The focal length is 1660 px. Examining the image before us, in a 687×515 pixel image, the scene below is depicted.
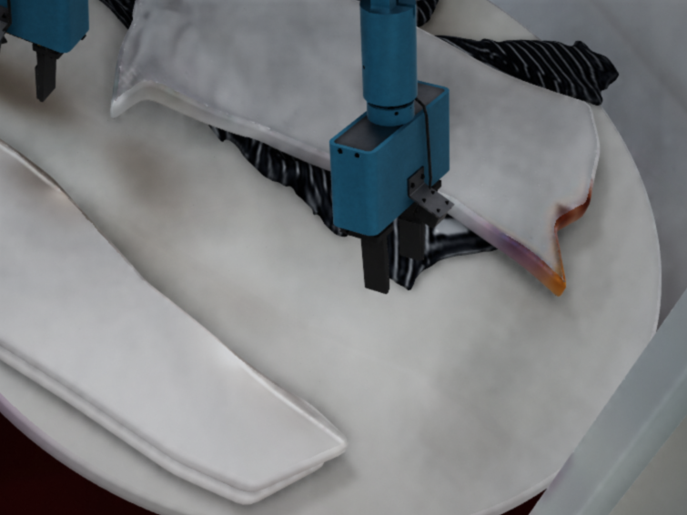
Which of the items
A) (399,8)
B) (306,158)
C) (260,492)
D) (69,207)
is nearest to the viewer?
(399,8)

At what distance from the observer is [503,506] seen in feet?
5.12

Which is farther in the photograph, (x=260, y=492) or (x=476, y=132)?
(x=476, y=132)

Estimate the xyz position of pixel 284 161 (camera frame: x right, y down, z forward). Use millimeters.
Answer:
(-61, -100, 1722)

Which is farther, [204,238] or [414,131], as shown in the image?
[204,238]

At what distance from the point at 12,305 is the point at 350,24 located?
53.4cm

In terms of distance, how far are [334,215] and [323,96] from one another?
32.6 centimetres

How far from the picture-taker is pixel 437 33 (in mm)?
1915

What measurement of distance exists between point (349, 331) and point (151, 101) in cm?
33.7

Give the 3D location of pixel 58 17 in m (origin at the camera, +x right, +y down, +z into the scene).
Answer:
(-0.252, -0.212, 1.465)

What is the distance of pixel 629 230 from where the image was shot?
180.4cm

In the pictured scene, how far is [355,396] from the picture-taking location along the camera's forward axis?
1.59 m

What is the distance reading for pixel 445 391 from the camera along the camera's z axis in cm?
162.1

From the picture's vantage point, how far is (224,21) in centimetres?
178.0

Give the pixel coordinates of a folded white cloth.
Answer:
[41,254]

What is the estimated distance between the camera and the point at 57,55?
1.51 metres

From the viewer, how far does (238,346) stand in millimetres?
1594

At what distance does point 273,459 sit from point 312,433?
5.1cm
